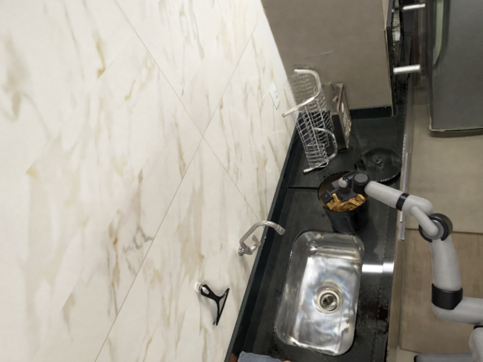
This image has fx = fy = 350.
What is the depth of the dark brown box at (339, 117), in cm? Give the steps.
Actual size ≈ 34.1 cm
Edges: (334, 88), (347, 152)
Size in pixels = √((347 − 334)² + (152 − 88)²) = 65 px
Distance from the camera = focal length × actual size / size in pixels = 350 × 34.1 / 65 = 183.6 cm
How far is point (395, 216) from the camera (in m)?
1.551
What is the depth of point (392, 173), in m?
1.682
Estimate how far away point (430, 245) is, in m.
1.122
